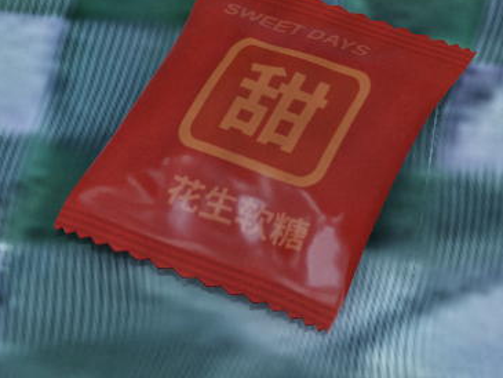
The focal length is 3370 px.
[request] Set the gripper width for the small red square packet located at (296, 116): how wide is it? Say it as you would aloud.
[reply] Five centimetres.
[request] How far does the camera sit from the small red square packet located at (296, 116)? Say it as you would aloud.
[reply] Sixty-four centimetres.
